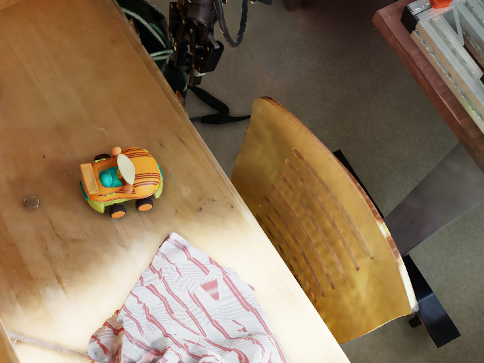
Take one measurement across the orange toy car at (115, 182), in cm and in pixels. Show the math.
Physical span ≈ 12.3 cm
Endpoints: (82, 191), (161, 171)
Apparent span = √((161 - 82)² + (191 - 171)²) = 81 px
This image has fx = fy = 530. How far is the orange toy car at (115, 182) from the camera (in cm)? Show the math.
Depth = focal length · physical span / apparent span = 530 · 12.3 / 81 = 80.5 cm
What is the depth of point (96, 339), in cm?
73.2
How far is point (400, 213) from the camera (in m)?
1.274
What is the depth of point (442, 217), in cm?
113.7
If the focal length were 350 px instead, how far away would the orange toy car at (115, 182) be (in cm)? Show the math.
Depth = focal length · physical span / apparent span = 350 · 12.3 / 81 = 53.1 cm
